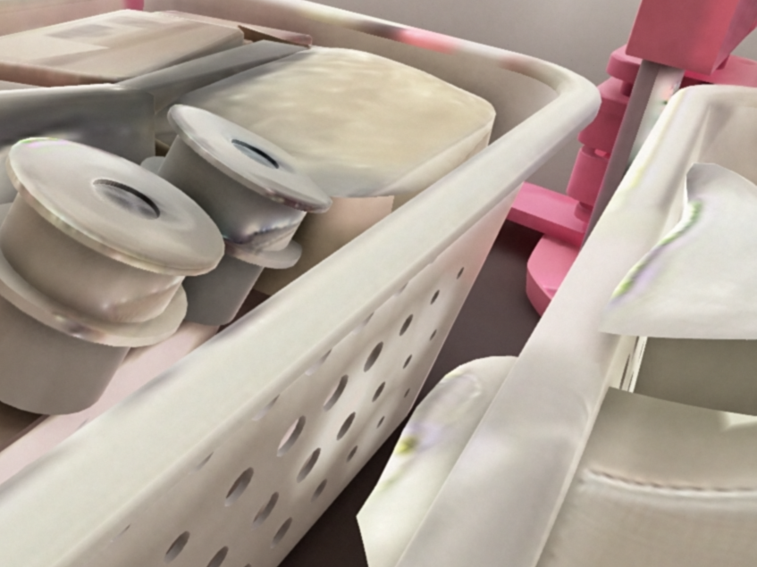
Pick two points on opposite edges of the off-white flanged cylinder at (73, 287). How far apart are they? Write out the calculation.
True span ≈ 5.1 cm
Edge pixels: (14, 406), (136, 164)
Apparent span = √((136 − 14)² + (406 − 164)²) = 271 px
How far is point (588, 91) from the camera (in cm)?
22.8
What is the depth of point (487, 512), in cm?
7.9
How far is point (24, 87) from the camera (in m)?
0.20
